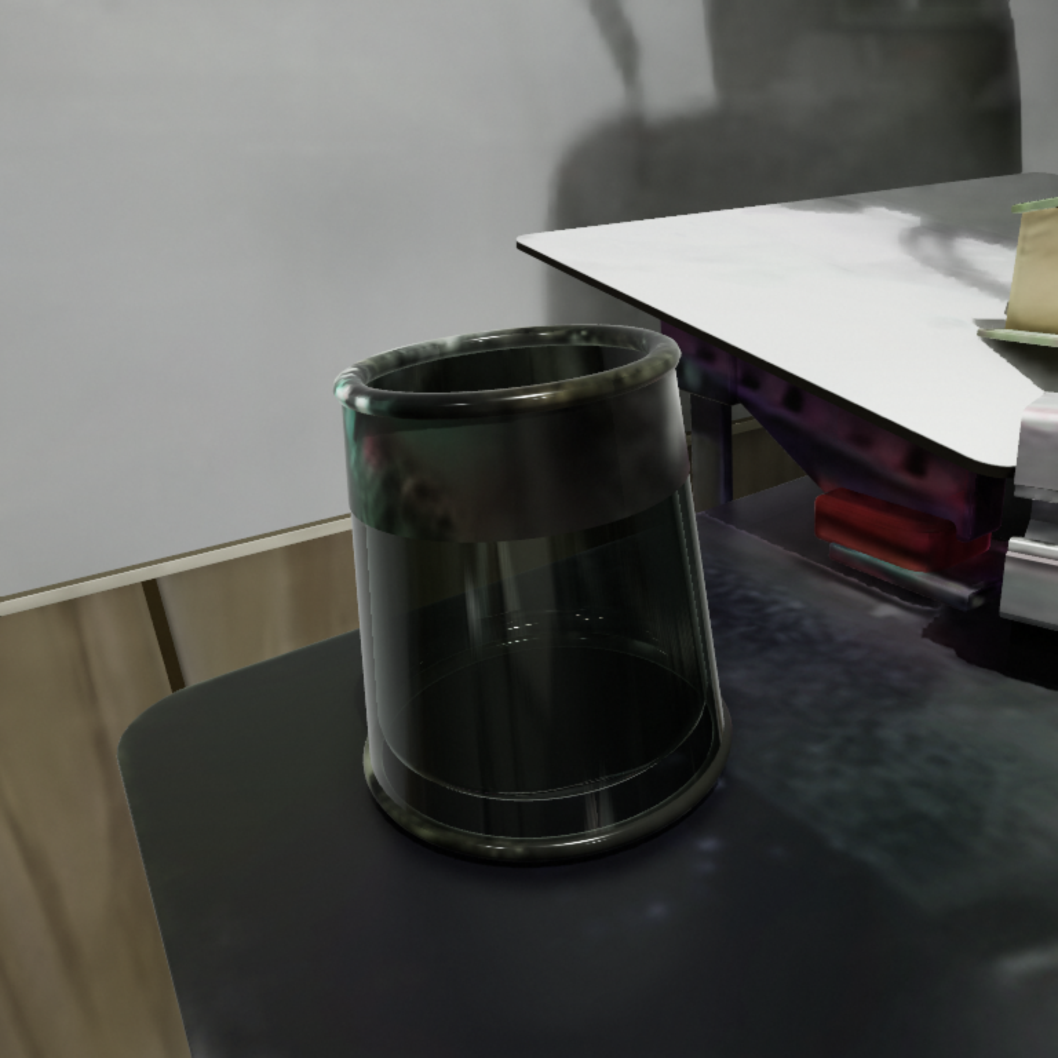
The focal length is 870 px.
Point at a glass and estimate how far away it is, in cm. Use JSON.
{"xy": [503, 672], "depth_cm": 12.3}
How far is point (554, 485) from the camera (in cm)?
11.5
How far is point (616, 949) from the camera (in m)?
0.116
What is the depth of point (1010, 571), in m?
0.156
